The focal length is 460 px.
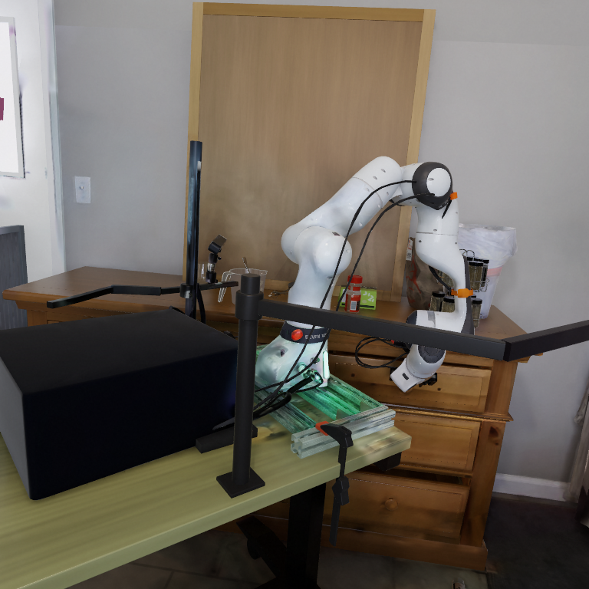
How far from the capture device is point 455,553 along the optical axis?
5.470 ft

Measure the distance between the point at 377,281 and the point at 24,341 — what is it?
1276 millimetres

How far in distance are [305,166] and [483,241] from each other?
0.721 metres

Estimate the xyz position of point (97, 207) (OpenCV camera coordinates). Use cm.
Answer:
(-88.8, -39.2, 205.8)

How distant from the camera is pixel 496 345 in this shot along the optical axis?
0.614 meters

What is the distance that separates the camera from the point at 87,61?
191.8 centimetres

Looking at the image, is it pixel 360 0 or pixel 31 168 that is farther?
pixel 31 168

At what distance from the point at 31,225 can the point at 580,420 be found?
2594mm

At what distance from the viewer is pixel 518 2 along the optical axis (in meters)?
1.681

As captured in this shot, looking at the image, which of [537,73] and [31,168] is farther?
[31,168]

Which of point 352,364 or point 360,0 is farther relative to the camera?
point 360,0

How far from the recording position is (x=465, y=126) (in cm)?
179.7

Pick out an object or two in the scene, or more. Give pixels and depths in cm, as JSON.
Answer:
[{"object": "red-lidded spice bottle", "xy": [355, 289], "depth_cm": 161.3}]

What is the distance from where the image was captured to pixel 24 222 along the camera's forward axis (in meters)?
2.108

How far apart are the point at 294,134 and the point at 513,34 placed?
34.98 inches

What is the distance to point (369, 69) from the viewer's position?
1.712 meters

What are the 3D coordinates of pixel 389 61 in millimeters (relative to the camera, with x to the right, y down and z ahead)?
(355, -865, 1699)

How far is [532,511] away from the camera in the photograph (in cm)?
199.5
